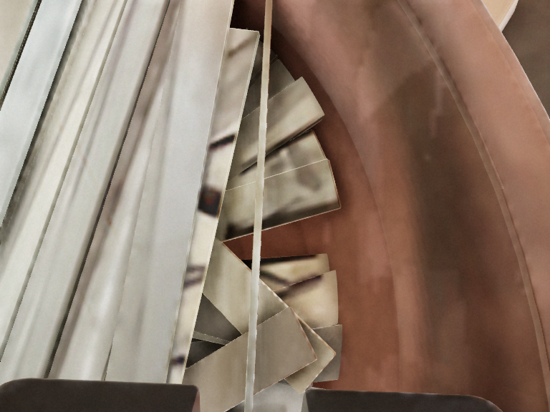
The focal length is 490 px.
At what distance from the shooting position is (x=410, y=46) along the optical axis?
4.81 inches

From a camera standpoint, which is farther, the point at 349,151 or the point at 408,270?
the point at 349,151

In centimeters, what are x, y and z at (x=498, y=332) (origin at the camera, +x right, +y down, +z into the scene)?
(4.9, 2.8, 10.8)

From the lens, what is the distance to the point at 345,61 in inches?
6.30

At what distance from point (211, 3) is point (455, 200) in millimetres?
121

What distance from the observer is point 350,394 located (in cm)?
4.7

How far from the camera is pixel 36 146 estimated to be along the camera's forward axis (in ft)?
0.63

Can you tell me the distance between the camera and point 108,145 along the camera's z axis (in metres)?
0.18

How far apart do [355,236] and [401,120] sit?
2.25 inches

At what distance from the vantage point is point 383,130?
151 millimetres

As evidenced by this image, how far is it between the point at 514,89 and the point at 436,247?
0.05 meters

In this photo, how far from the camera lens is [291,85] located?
196 mm

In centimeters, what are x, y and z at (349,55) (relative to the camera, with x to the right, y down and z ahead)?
(2.4, -4.8, 15.6)

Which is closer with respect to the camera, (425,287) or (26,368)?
(425,287)

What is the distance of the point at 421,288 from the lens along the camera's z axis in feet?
0.47

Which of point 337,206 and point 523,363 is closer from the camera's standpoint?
point 523,363

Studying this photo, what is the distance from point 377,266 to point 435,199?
0.05m
